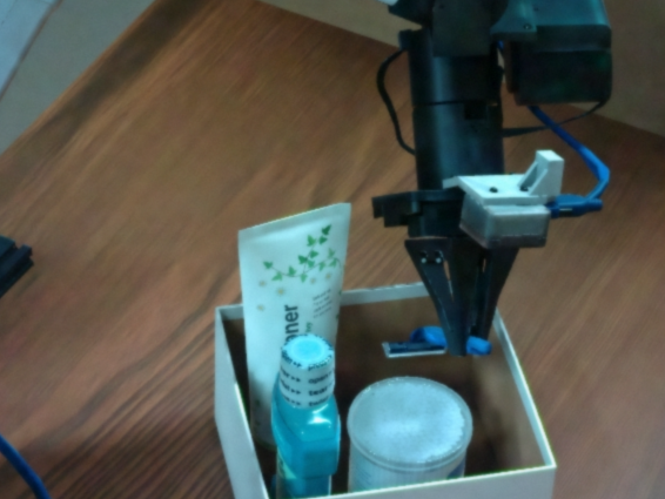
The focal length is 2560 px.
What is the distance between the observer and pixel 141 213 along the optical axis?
1.921m

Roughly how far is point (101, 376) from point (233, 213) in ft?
0.656

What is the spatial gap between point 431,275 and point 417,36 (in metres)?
0.154

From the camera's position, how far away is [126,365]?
179.5 cm

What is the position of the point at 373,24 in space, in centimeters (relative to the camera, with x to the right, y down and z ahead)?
(3.3, -18.4, 208.9)

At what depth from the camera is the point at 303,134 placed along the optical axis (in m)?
2.000

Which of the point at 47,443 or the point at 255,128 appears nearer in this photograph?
the point at 47,443

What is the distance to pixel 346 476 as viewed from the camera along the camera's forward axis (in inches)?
67.62

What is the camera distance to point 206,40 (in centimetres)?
208.9

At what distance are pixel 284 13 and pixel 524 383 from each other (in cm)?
57.6

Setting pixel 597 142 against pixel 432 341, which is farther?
pixel 597 142

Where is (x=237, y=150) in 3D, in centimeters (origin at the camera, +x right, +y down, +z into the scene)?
(-7.3, -7.6, 198.1)

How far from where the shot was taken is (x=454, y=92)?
161.4 centimetres

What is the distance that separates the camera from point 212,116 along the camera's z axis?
6.602ft

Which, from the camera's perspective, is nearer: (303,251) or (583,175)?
(303,251)

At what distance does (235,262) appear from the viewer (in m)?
1.882

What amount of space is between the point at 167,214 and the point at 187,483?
0.279 meters
